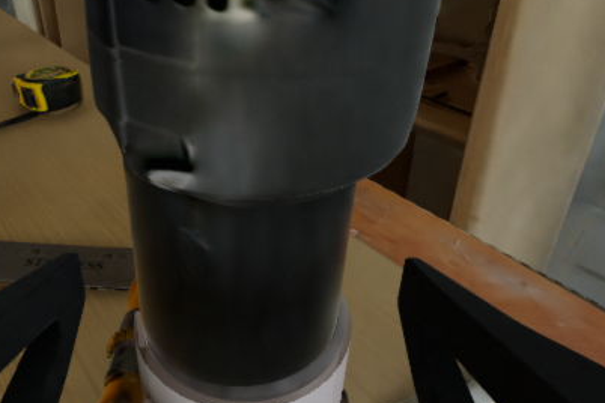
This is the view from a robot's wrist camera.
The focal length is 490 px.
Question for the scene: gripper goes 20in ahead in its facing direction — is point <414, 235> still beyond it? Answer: no
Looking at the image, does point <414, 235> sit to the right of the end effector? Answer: yes
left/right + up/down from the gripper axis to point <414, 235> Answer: right: 5.4in and down: 6.6in
